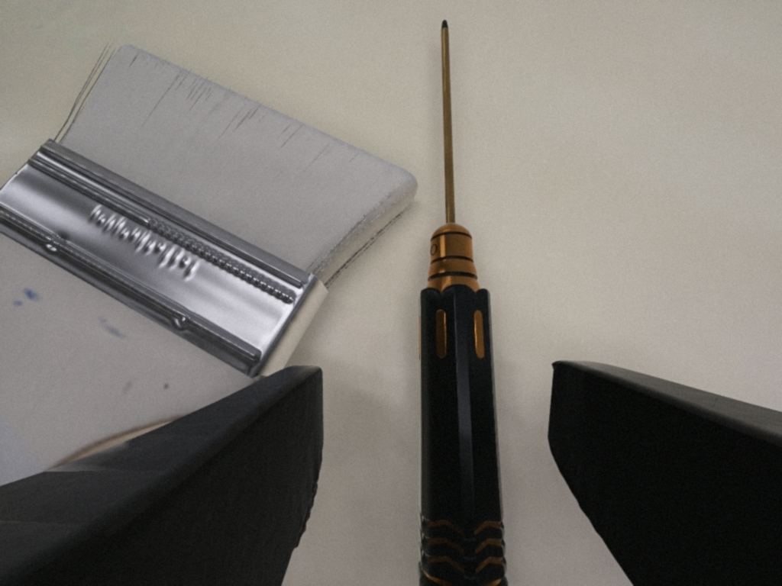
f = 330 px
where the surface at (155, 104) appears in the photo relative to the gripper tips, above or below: Above.
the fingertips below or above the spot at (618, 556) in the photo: Above.
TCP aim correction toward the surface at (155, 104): 3.1 inches to the left / 2.9 inches up.
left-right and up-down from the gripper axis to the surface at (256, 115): 1.9 inches to the left / 2.8 inches up.
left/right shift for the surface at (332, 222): 1.0 inches to the left.
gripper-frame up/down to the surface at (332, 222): 1.5 inches up.
